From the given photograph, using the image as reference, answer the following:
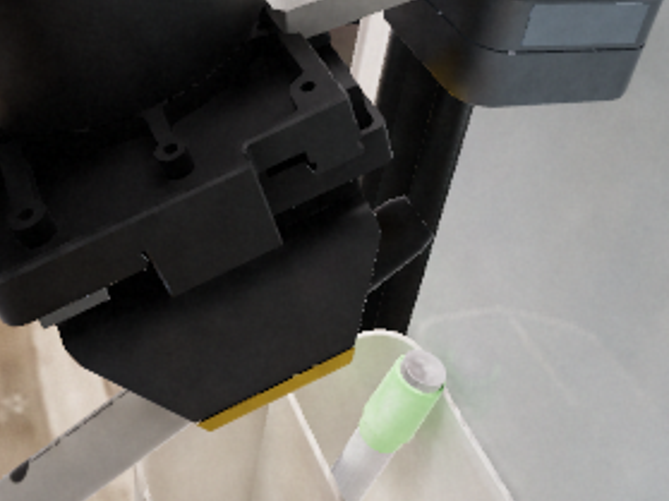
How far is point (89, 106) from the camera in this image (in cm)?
14.7

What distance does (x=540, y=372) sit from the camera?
28.9 cm

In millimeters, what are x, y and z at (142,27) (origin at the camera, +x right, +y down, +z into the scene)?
(-28, -33, 141)

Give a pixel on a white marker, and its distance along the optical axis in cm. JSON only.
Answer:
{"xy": [44, 487], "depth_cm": 23.4}

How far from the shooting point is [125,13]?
0.453 feet

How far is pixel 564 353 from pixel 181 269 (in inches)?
6.43

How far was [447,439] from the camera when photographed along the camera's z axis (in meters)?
0.340

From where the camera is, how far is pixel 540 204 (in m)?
0.276

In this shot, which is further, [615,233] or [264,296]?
[615,233]

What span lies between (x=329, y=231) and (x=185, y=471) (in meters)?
0.215

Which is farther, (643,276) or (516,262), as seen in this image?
(516,262)

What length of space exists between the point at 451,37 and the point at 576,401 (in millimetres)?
139

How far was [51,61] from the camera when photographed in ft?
0.460

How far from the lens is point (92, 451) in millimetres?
233

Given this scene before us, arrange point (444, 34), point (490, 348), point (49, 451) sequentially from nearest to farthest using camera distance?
1. point (444, 34)
2. point (49, 451)
3. point (490, 348)

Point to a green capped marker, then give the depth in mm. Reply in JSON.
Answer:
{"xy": [360, 463], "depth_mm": 355}

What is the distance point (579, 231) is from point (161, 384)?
5.19 inches

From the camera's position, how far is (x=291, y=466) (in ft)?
1.130

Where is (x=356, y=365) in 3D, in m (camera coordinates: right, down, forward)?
(0.008, 0.044, 0.365)
